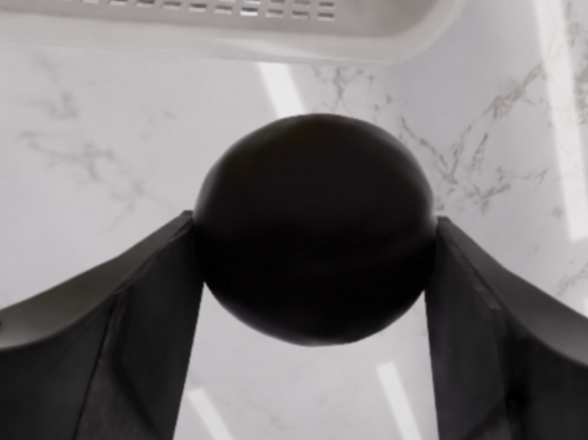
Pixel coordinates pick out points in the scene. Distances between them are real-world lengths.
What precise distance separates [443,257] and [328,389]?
35.2 centimetres

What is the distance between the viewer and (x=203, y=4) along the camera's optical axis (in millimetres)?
258

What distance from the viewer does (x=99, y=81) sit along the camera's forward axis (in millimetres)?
358

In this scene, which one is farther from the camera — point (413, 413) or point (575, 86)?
point (413, 413)

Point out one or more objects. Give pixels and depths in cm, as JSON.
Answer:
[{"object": "black fake fruit", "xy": [299, 238], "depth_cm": 12.2}]

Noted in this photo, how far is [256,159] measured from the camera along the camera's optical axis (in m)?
0.129

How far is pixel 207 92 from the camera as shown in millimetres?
359

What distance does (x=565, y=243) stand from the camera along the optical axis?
1.293 ft

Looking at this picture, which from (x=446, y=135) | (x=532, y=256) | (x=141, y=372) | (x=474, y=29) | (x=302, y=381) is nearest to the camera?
(x=141, y=372)

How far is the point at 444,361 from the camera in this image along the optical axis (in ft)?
0.405

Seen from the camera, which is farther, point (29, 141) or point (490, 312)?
point (29, 141)

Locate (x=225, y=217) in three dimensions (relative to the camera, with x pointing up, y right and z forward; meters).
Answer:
(0.000, -0.014, 0.128)

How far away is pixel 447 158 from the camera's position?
0.371 meters

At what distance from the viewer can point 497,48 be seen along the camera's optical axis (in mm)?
341

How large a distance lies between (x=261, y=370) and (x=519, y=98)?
260 millimetres

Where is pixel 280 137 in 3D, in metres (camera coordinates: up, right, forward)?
(0.017, -0.003, 0.131)

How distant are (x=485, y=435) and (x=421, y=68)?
0.934 ft

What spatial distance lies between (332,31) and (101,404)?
0.186 metres
